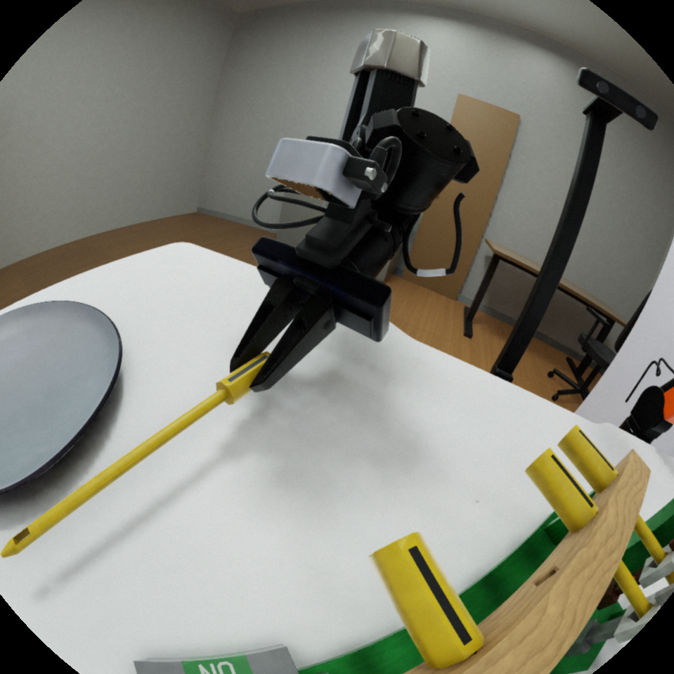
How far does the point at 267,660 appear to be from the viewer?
2.45 inches

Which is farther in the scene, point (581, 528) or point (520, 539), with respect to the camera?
point (520, 539)

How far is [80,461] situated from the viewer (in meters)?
0.12

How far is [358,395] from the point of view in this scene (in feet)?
0.82

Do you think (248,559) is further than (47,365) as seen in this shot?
No

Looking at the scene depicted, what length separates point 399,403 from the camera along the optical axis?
25.2cm

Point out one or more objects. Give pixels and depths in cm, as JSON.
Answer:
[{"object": "yellow rod", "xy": [244, 374], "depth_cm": 16.9}]

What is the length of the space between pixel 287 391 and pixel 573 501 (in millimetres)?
210

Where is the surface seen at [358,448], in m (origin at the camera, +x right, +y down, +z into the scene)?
(0.016, 0.081, 0.201)

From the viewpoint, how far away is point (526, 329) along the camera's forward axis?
0.38 meters

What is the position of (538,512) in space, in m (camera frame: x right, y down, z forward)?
(0.165, 0.144, 0.168)

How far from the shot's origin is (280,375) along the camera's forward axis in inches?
7.11

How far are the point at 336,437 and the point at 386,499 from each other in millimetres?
59

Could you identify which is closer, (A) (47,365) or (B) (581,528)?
(B) (581,528)

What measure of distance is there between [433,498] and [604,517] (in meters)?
0.12

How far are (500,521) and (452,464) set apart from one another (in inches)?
2.46

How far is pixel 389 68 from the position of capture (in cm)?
19.9

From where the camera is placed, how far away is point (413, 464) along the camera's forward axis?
198mm
